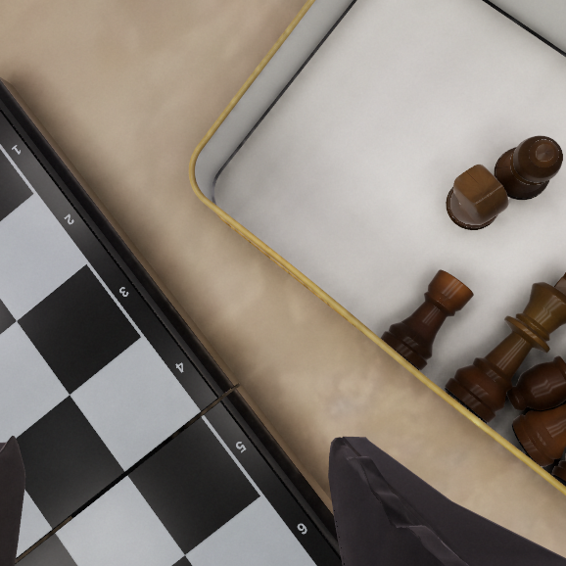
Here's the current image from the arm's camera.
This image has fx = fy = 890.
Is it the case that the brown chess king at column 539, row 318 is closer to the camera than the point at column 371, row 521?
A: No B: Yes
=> A
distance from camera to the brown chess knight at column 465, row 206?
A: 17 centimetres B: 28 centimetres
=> B
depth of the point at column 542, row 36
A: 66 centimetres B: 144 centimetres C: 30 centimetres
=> C
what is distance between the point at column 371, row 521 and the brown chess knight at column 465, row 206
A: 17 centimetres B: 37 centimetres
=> A
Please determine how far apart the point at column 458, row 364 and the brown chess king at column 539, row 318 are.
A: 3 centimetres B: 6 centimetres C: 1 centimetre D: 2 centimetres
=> A
